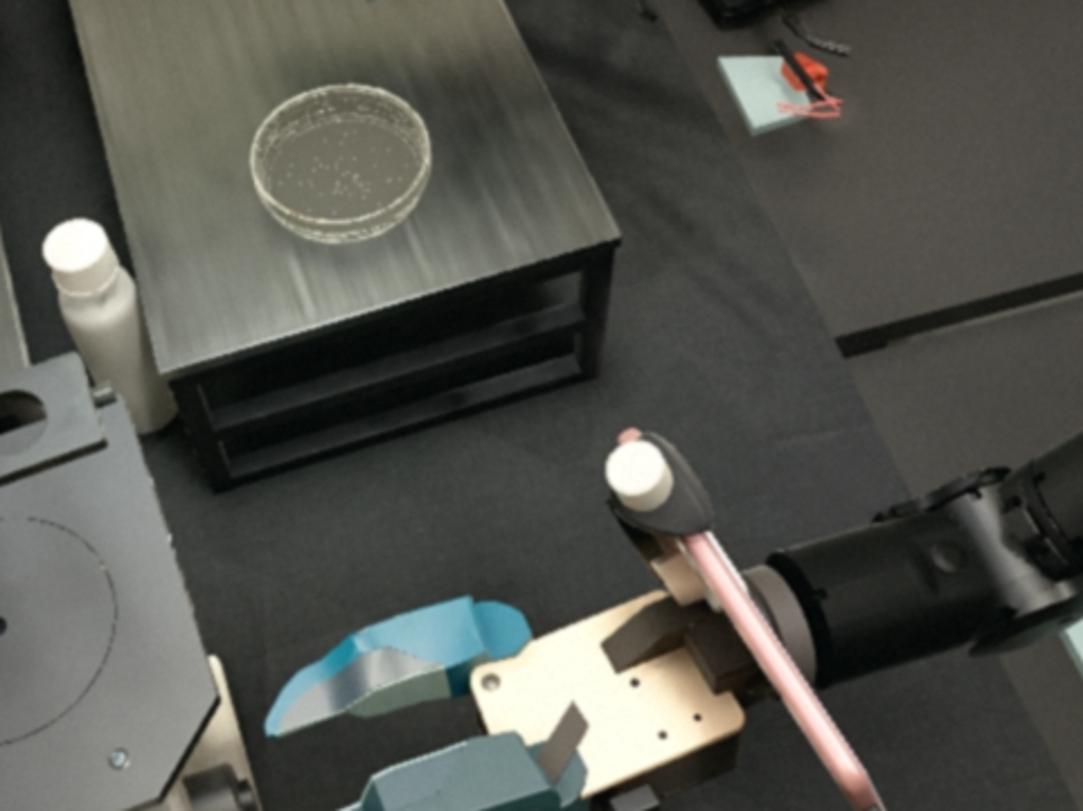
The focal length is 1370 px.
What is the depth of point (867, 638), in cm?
52.5
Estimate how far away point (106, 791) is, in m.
0.58
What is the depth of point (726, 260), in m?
0.92
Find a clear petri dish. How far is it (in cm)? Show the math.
Position in the image: (327, 165)
Edge pixels: (254, 177), (429, 142)
Size in the image = √((429 − 254)² + (177 − 142)²) = 178 px
True size ≈ 10.0 cm
Depth = focal length × true size / size in the image = 1370 × 10.0 / 178 = 77.0 cm
